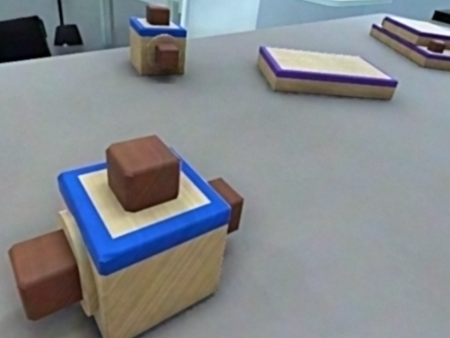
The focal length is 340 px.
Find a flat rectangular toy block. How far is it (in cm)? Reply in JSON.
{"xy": [352, 70], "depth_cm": 26.1}
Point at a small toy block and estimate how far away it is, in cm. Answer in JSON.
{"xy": [117, 214], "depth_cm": 7.4}
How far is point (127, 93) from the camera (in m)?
0.204
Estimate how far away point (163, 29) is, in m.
0.221
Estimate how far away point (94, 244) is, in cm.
6.6
